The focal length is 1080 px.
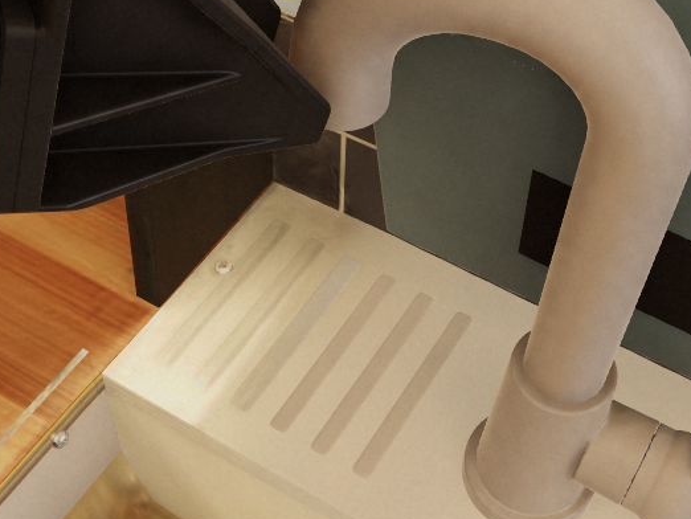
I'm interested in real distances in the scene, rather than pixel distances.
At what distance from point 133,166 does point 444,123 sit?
120mm

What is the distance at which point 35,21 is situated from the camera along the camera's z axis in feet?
0.66

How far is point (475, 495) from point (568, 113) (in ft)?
0.51

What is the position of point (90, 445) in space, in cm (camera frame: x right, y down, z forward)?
(-10.3, 7.5, 44.7)

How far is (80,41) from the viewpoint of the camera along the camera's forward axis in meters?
0.22

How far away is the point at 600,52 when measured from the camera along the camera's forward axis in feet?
0.76

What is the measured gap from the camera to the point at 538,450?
35.2cm

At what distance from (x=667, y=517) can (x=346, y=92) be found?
6.95 inches

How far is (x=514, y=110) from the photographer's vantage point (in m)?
0.31

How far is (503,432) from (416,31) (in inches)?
6.35

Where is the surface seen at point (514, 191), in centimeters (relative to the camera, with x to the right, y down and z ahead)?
(5.4, -2.2, 34.4)

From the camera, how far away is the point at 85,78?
0.23 m

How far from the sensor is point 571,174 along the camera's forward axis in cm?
32.0

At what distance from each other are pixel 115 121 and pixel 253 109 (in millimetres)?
33

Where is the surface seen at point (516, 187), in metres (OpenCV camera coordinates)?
(0.055, -0.023, 0.341)

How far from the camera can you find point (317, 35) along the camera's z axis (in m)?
0.26

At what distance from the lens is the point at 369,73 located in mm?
268
